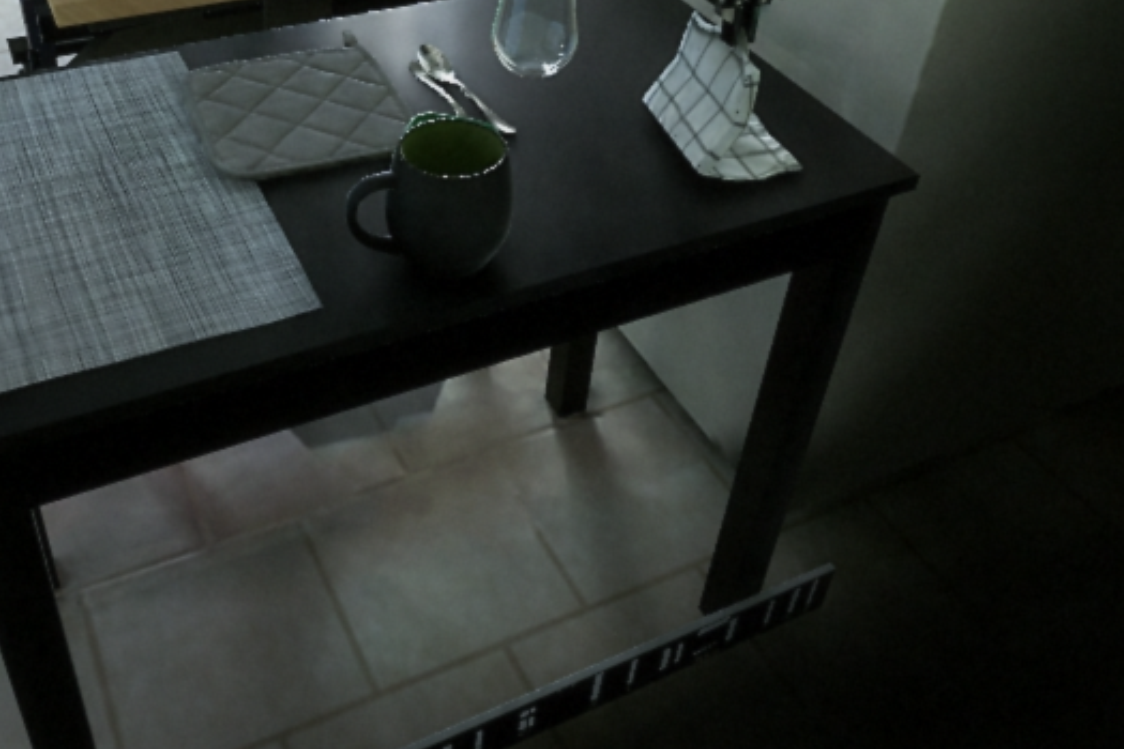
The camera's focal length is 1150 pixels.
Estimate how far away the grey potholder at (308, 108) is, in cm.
119.5
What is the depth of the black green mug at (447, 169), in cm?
94.7
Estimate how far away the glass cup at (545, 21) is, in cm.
119.3
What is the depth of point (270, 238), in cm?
98.2
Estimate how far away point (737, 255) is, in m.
1.07
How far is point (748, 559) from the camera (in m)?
1.44
